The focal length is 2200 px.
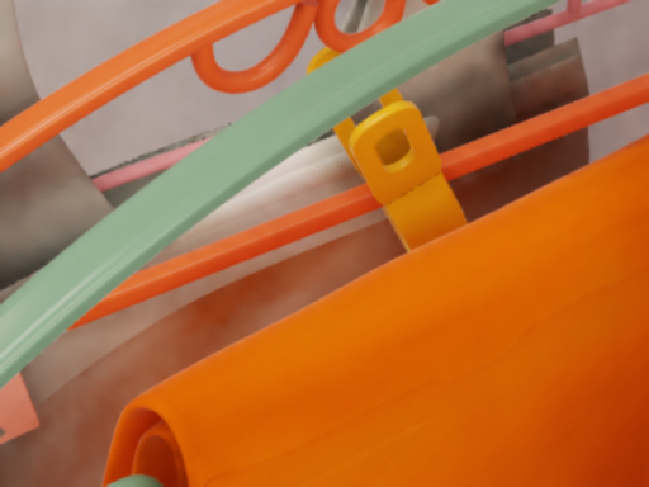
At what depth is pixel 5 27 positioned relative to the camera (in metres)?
0.483

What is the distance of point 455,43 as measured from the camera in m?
0.411

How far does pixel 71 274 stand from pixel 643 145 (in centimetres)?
17.9

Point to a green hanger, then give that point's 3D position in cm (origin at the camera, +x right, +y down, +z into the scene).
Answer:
(422, 38), at (1.8, -3.8, 40.9)

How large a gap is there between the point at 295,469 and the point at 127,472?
1.73 inches

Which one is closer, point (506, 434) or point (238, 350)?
point (238, 350)

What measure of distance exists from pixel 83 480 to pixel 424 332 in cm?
13.8

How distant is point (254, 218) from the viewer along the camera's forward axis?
1.806 ft

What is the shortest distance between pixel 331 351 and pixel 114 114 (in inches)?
18.75

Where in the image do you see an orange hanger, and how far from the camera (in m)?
(60, 110), 0.474 m

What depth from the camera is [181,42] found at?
475 millimetres

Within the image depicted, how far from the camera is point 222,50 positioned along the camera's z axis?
837 millimetres

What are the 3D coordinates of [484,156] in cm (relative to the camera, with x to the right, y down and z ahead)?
(3.9, -2.1, 53.4)

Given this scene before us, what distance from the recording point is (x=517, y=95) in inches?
22.76

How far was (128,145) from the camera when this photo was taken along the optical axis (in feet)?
3.008

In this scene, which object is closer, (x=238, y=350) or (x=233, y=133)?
(x=233, y=133)

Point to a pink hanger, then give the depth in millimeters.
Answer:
(576, 8), 587 millimeters

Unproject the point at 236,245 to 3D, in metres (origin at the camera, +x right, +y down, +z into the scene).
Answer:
(-0.021, 0.000, 0.517)

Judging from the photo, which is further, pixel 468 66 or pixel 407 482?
pixel 468 66

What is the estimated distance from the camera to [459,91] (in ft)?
1.845
